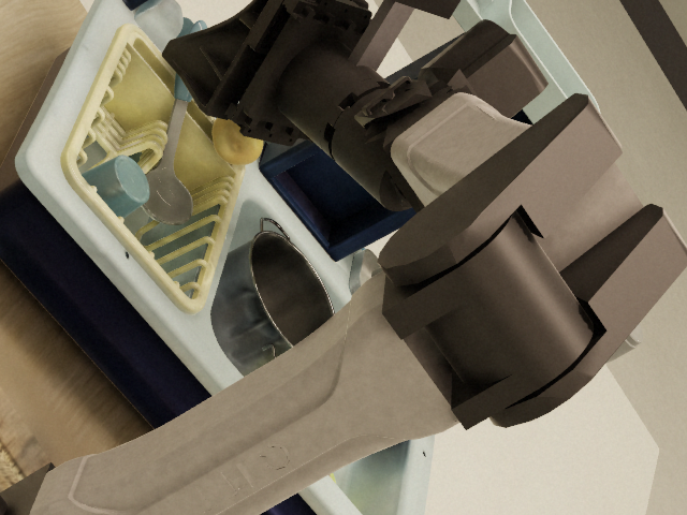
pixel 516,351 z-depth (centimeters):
85
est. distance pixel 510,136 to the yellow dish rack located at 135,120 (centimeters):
39
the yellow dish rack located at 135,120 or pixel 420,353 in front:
pixel 420,353
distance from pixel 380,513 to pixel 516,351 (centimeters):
50
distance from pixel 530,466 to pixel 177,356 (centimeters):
70
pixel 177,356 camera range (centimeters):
119
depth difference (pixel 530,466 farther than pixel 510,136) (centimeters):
84
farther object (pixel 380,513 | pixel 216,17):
pixel 216,17
